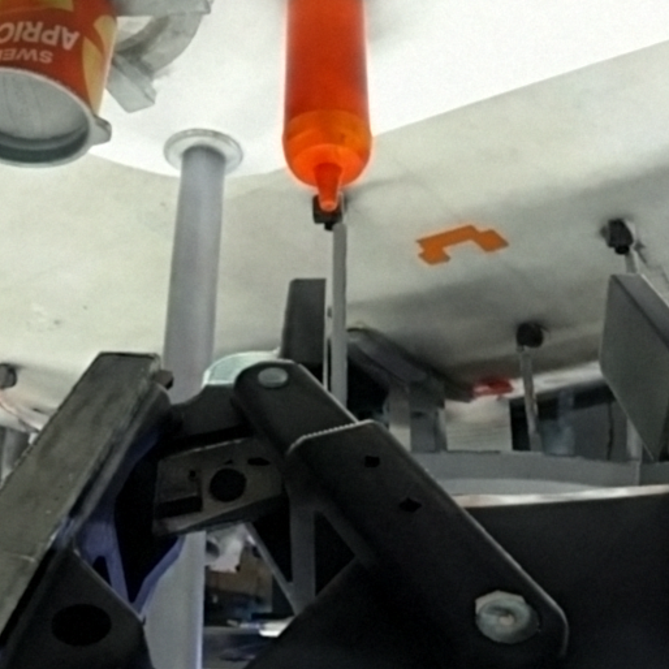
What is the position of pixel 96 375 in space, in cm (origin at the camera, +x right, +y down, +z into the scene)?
(-3.2, 0.6, 11.4)

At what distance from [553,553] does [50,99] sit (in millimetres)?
286

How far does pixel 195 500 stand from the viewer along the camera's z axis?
121 millimetres

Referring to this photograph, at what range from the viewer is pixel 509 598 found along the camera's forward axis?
7.7 cm

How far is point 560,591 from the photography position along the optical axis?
0.086m

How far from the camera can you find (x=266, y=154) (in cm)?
46.8

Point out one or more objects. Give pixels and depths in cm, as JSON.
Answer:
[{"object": "orange tin can", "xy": [37, 14], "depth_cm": 29.1}, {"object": "orange-red sauce bottle", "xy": [314, 38], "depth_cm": 32.6}]

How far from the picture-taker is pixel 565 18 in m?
0.364

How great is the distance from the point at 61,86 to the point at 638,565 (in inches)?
10.42

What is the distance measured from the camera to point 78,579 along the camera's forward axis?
0.083m

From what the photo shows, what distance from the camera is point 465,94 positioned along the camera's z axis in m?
0.417

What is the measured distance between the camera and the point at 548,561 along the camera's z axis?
0.297 feet

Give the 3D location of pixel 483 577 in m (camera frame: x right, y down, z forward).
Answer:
(0.014, 0.023, 0.080)
